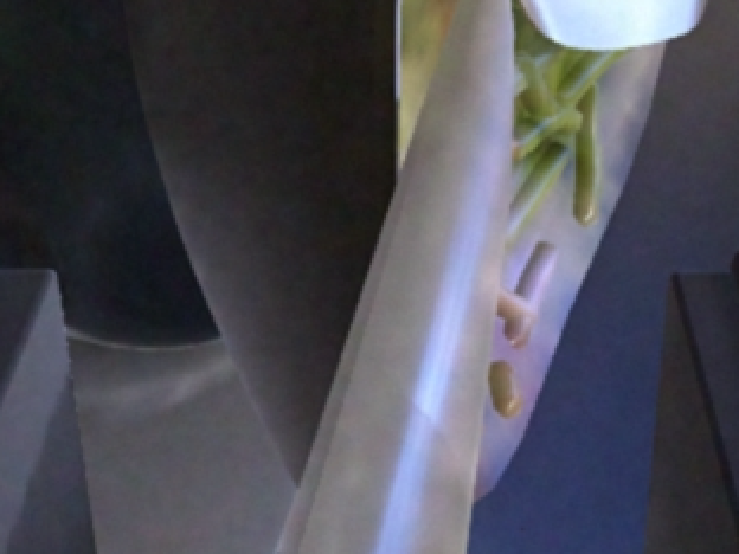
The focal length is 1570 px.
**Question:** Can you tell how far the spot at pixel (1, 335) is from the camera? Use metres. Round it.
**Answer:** 0.07

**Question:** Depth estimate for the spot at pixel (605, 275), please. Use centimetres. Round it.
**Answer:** 40

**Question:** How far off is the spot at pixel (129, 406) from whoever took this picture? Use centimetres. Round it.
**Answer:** 35

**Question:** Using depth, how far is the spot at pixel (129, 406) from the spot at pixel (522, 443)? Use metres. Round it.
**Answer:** 0.09

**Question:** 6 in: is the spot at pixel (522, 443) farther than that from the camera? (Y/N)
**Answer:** Y

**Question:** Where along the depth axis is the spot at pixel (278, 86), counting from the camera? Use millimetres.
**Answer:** 161

